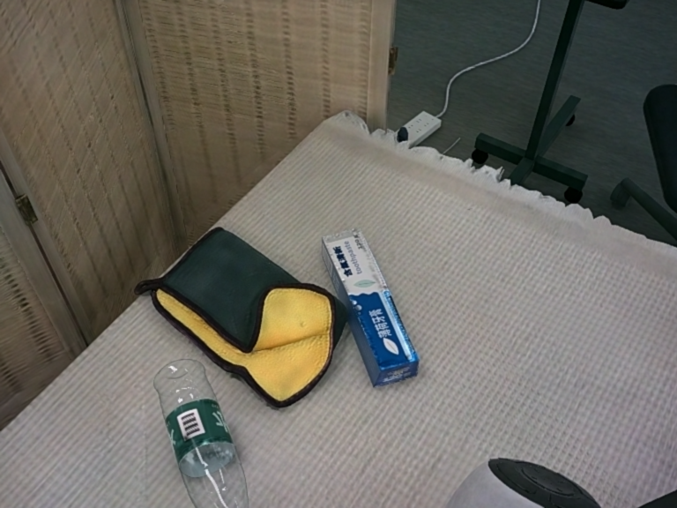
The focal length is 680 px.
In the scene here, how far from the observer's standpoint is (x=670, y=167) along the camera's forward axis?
4.965 feet

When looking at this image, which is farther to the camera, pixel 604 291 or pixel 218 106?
pixel 218 106

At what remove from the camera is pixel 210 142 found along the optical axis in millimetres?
1364

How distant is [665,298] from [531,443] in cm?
31.3

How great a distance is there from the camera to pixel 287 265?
96.6cm

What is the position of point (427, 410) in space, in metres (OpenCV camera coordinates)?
(0.106, 0.188, 0.817)

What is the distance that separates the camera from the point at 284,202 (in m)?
1.048

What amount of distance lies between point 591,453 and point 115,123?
92.2 centimetres

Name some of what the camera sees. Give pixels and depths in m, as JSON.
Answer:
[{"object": "wheeled stand", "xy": [532, 164], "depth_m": 2.079}, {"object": "clear plastic bottle", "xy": [181, 380], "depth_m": 0.767}]

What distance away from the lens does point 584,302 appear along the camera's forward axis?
3.051ft

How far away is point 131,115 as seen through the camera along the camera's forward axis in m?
1.274

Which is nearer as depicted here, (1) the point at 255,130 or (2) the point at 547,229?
(2) the point at 547,229

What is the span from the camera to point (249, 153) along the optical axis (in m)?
1.352

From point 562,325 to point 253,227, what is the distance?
45.8 centimetres

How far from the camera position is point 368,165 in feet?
3.647

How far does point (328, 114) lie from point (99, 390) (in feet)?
2.097

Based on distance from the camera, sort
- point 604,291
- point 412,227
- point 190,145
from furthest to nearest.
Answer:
point 190,145
point 412,227
point 604,291

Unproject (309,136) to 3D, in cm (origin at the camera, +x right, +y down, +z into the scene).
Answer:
(-4.9, -20.0, 115.4)
